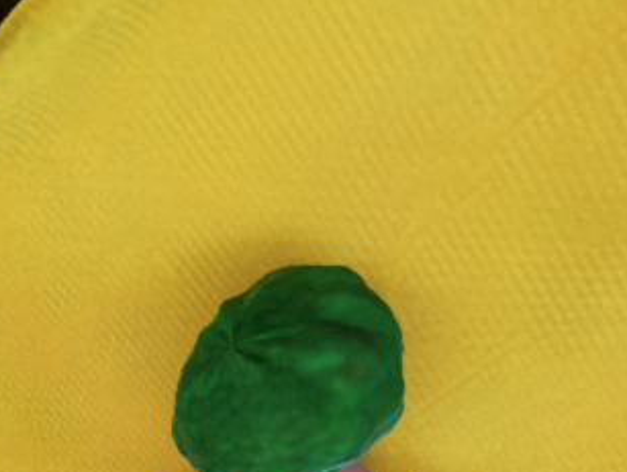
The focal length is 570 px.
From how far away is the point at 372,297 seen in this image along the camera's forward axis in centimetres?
11.7

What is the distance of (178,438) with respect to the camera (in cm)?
11.9

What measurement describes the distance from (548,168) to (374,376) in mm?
71

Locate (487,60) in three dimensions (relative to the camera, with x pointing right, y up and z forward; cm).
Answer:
(3.8, 3.9, 13.4)

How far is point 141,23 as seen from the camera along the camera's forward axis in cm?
12.7

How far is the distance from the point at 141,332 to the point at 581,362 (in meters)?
0.12

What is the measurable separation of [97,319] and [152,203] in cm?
3.4

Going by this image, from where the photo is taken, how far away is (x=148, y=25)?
12.7cm

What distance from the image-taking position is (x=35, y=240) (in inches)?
5.35

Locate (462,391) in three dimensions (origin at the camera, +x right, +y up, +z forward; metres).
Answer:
(0.039, -0.042, 0.153)

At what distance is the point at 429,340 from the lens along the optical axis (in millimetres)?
149

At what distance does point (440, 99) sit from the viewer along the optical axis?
136 millimetres

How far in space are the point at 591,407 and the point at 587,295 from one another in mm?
33

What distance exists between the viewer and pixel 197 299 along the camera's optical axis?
142 mm
